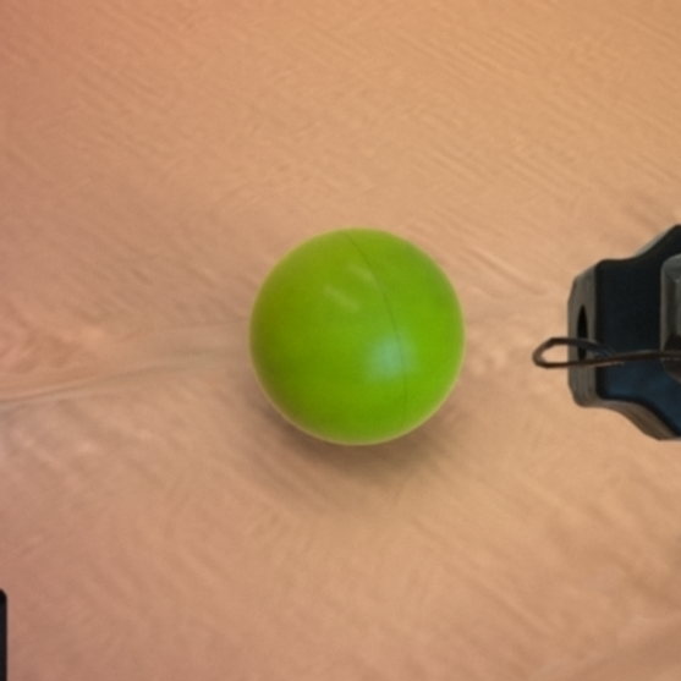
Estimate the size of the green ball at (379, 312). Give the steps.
Physical size ~ 6.1 cm
Edges: (279, 413), (433, 259)
Size in the image = sqrt((433 - 279)**2 + (413 - 259)**2) = 218 px
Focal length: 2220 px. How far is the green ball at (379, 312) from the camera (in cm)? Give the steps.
Distance from the camera = focal length * physical size / size in the image = 2220 * 6.1 / 218 = 62.1 cm
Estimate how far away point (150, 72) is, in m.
0.792
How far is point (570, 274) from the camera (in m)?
0.718
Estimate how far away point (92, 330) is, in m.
0.674
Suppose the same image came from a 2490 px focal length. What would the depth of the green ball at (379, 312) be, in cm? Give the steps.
Distance from the camera = focal length * physical size / size in the image = 2490 * 6.1 / 218 = 69.7 cm
